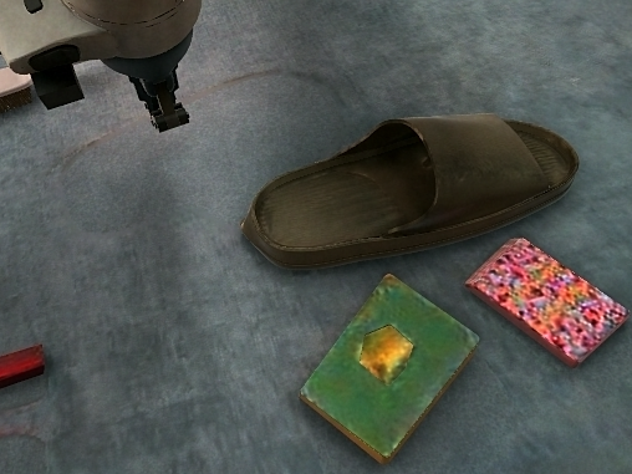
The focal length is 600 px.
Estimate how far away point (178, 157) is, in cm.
60.8
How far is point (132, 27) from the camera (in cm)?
33.7
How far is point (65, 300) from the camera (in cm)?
54.2
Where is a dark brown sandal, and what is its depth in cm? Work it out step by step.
Position in the image: (317, 204)
Edges: (245, 217), (574, 151)
Size in the image = √((574 - 245)² + (217 - 151)²) = 336 px
True size ≈ 29.1 cm
Distance from the camera = focal length × true size / size in the image = 600 × 29.1 / 336 = 52.0 cm
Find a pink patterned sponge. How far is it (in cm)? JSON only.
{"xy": [571, 322], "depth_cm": 45.1}
